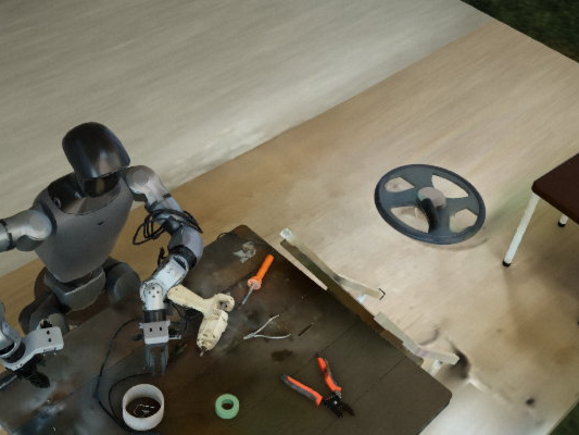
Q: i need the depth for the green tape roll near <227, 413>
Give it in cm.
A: 173 centimeters
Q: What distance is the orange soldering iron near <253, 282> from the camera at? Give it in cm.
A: 200 centimeters
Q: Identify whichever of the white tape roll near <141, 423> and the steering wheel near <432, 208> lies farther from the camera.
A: the steering wheel
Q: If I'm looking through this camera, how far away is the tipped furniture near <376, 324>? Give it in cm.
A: 183 centimeters
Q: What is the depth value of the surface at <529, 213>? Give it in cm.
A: 305 centimeters
